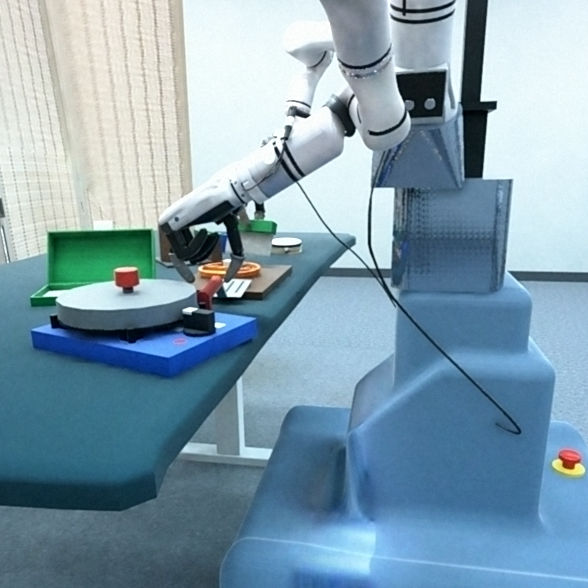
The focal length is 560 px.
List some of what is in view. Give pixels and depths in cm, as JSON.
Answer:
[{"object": "stove", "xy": [198, 326], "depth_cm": 61.3}, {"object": "pan lid", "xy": [94, 309], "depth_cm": 58.6}]

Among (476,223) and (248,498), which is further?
(248,498)

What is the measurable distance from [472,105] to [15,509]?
5.117ft

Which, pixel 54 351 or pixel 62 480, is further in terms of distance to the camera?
pixel 54 351

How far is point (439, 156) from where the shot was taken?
798 mm

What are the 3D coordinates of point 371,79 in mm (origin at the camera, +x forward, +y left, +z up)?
(590, -80, 220)

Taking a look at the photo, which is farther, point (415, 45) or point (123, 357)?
point (415, 45)

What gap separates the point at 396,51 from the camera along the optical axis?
75.1 cm

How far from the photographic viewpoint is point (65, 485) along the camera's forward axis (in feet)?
1.242

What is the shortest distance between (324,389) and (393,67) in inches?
75.15

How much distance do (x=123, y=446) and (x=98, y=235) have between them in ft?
2.082

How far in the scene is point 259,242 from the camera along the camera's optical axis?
1045mm

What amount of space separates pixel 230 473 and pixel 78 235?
3.394ft

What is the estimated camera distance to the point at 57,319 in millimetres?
645

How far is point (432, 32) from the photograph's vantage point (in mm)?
717

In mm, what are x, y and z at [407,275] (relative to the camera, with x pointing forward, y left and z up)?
(891, -179, 29)

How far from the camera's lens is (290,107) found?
67.6 cm

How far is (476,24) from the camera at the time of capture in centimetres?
87.0
